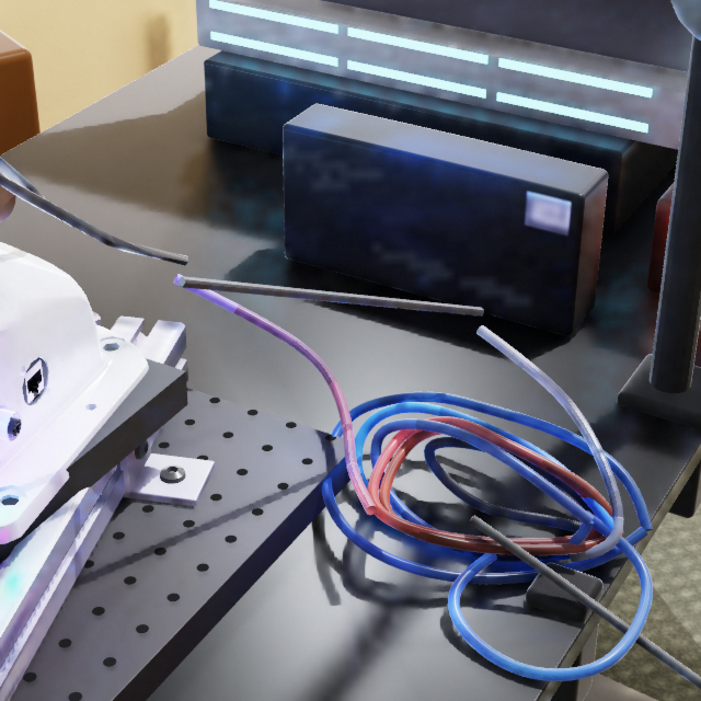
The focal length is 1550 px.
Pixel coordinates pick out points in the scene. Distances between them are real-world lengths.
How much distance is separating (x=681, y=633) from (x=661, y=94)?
95.5 cm

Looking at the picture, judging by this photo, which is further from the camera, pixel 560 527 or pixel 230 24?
pixel 230 24

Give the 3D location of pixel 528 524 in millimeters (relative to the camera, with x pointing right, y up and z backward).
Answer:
(95, -92, -826)

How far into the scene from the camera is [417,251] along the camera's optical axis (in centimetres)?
100.8

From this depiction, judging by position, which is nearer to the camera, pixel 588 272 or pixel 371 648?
pixel 371 648

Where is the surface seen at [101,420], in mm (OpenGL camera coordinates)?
(-122, -34, -761)

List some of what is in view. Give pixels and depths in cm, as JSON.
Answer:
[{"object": "small computer", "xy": [475, 206], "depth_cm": 97.0}]

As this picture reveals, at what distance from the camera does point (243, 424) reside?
0.87 meters

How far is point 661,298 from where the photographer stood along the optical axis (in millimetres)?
898

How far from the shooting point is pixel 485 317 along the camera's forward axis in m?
1.01

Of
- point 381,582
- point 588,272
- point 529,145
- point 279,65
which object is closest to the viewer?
point 381,582

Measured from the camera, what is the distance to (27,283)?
2.391 ft

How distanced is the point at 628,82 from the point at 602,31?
46mm

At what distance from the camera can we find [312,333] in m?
0.99

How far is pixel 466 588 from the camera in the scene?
0.78m

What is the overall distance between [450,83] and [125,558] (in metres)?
0.50

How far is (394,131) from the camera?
1005mm

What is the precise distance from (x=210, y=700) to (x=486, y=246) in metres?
0.38
